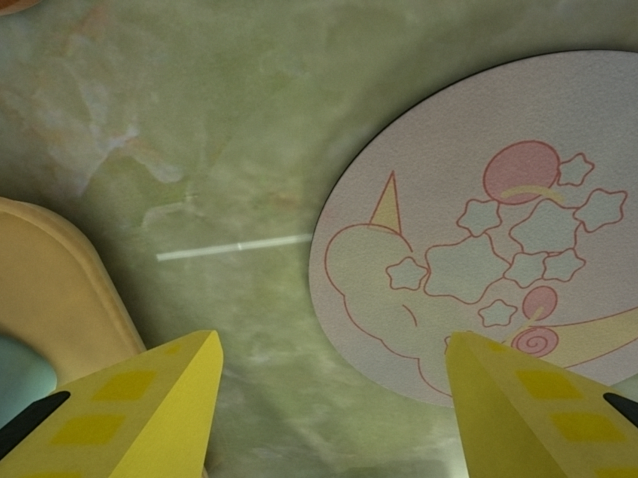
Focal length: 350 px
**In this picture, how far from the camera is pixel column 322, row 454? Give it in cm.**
24.1 cm

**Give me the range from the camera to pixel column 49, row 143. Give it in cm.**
13.7 cm

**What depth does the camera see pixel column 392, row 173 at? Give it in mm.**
127 mm

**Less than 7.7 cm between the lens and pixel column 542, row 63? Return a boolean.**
false

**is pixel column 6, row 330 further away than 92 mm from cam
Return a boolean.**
true

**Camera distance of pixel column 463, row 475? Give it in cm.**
24.0 cm

